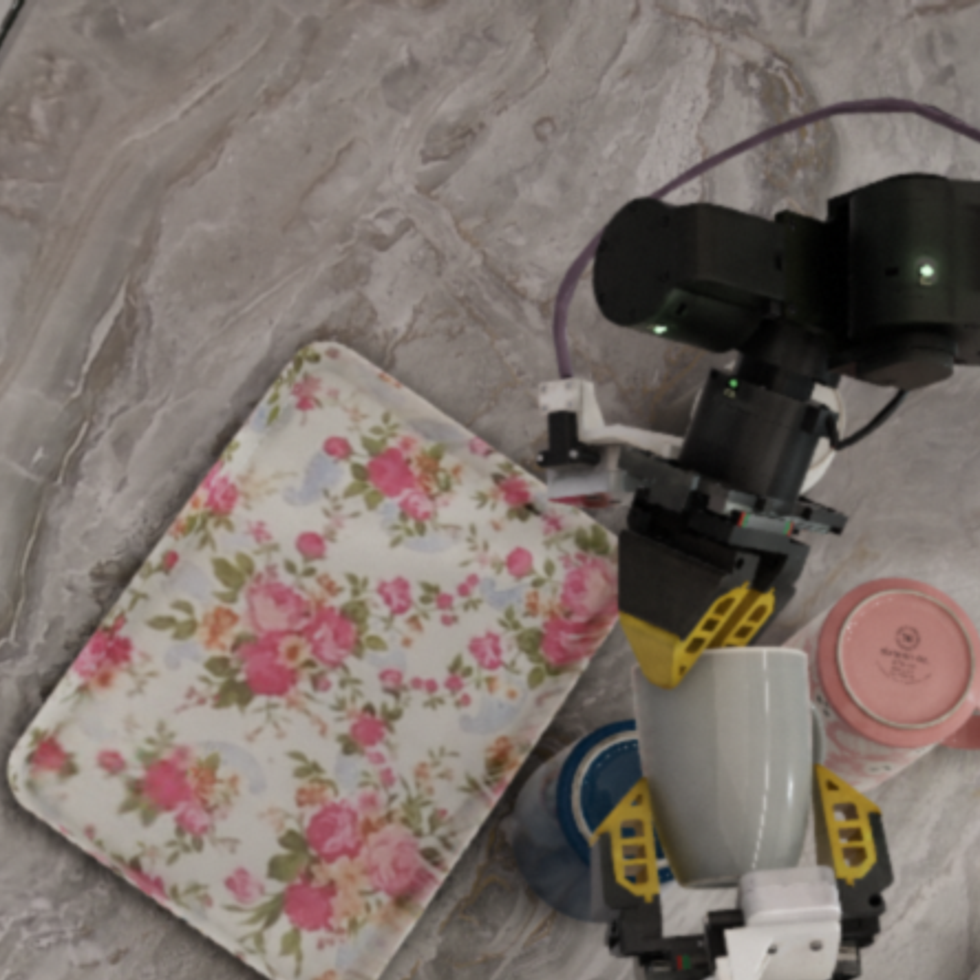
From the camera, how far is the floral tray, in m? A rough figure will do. 2.2 meters
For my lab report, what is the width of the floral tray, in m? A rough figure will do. 0.2 meters
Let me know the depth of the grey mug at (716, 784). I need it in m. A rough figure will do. 2.0 meters
